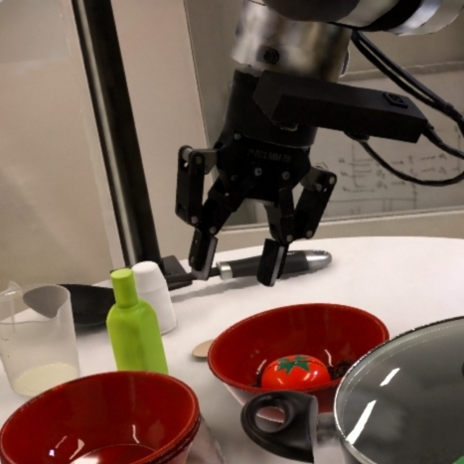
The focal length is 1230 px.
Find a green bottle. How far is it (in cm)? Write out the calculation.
Location: (139, 324)
Opposite edges: (108, 330), (157, 319)
Size in pixels = √((157 - 108)² + (330 - 319)²) = 50 px
Actual size ≈ 4.7 cm
Depth = focal length × actual size / size in pixels = 1230 × 4.7 / 50 = 115.6 cm
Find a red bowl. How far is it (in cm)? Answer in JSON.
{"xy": [91, 444], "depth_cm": 105.5}
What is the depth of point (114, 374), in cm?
106.3
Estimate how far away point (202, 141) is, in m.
2.469
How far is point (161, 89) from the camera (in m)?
2.427
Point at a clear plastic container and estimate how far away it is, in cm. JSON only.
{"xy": [24, 338], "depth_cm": 114.6}
